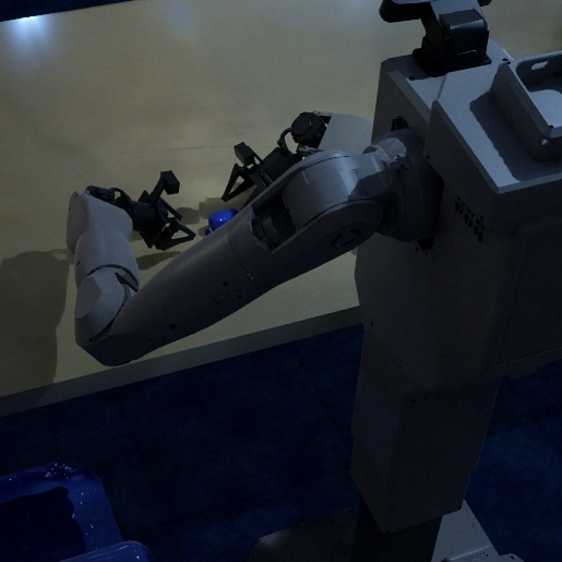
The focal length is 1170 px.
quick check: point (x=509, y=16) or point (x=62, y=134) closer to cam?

point (x=62, y=134)

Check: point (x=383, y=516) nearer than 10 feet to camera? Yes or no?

Yes.

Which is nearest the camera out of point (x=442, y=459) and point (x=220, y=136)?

point (x=442, y=459)

